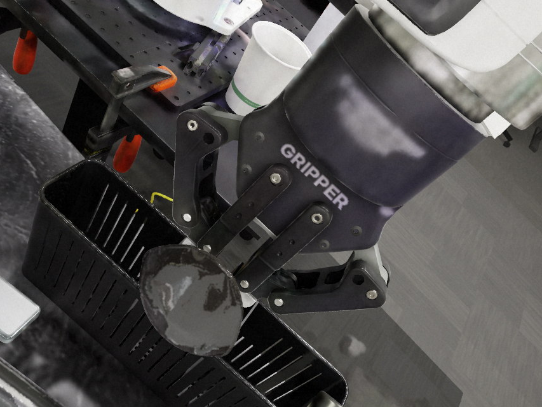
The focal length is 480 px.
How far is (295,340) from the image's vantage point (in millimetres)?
357

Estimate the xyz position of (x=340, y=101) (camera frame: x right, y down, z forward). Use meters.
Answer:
(0.025, -0.037, 0.173)

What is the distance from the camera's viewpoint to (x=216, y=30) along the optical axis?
656 millimetres

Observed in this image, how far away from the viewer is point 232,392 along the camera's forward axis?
12.86 inches

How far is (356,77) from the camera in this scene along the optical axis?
169mm

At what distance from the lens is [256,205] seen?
21.8cm

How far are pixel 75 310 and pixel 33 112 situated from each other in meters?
0.233

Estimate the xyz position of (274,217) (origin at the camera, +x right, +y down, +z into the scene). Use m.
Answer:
(0.002, 0.006, 0.225)

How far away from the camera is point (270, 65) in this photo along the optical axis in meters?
0.588

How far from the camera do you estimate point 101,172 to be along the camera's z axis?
1.180 feet

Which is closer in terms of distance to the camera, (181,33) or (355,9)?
(355,9)

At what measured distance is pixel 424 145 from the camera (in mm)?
172

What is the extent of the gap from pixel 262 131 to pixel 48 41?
469mm

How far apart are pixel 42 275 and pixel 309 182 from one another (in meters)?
0.261

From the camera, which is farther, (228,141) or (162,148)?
(162,148)

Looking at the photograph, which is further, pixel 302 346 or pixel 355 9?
pixel 302 346

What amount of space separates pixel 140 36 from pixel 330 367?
0.484m
